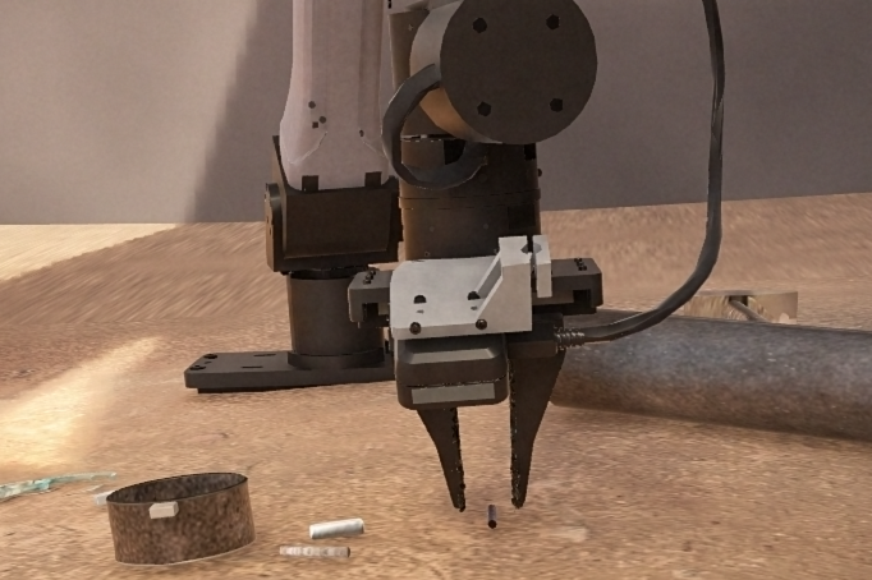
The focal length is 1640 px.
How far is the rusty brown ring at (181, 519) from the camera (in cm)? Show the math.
Actual size ~ 5.8 cm
Edge pixels: (111, 530), (251, 509)
Apparent size = sqrt((251 - 111)**2 + (530 - 509)**2) = 142 px
Depth = focal length * actual size / apparent size = 1640 * 5.8 / 142 = 67.0 cm
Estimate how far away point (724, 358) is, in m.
0.84
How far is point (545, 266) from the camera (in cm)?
58.3
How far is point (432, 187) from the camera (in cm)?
61.9
